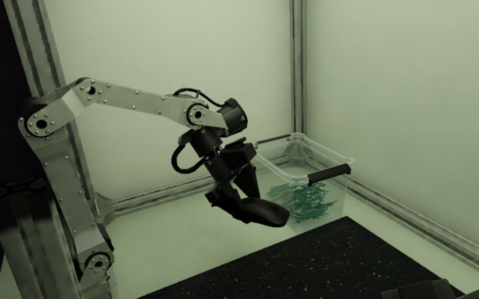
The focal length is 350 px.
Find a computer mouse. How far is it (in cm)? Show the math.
Pixel: (278, 219)
Edge pixels: (261, 224), (267, 200)
Size in the image = √((267 - 261)² + (224 - 200)²) = 25 px
Physical size ≈ 5.1 cm
Depth = focal length × physical size / size in the image = 350 × 5.1 / 25 = 71.4 cm
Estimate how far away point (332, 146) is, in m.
1.156
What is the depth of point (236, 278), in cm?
76.3
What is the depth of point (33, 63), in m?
0.844
